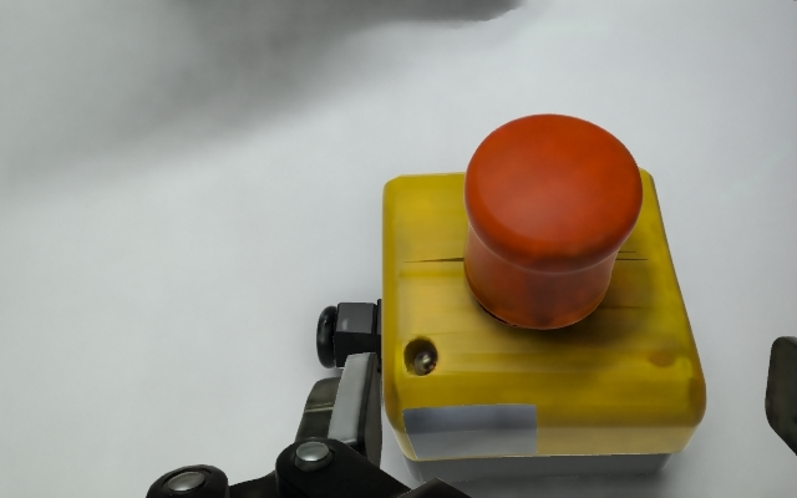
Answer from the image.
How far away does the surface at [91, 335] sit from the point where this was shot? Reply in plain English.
In camera coordinates, the surface at [91, 335] has a depth of 0.238 m.
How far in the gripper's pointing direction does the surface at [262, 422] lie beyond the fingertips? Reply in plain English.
In the pointing direction, the distance still to close between the jaws and the surface at [262, 422] is 0.043 m.
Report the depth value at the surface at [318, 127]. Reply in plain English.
In this image, the depth of the surface at [318, 127] is roughly 0.285 m.
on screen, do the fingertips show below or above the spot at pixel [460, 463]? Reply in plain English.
In the image, the fingertips are above the spot at pixel [460, 463].
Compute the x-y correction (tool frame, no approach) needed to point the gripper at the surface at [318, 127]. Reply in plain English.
Relative to where the gripper currently aims, the surface at [318, 127] lies 0.073 m left and 0.040 m up.
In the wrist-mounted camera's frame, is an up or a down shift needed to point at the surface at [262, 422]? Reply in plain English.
Seen from the hand camera, aiming at the surface at [262, 422] calls for a shift down.
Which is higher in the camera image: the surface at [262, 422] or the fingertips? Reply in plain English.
The fingertips are higher in the camera image.
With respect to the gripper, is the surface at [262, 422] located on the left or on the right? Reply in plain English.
With the gripper as reference, the surface at [262, 422] sits to the left.
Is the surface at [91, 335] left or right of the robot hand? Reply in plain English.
With the gripper as reference, the surface at [91, 335] sits to the left.
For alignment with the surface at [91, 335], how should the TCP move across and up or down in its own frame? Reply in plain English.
To center the surface at [91, 335] on the tool axis, the gripper moves 0.145 m left and 0.023 m down.
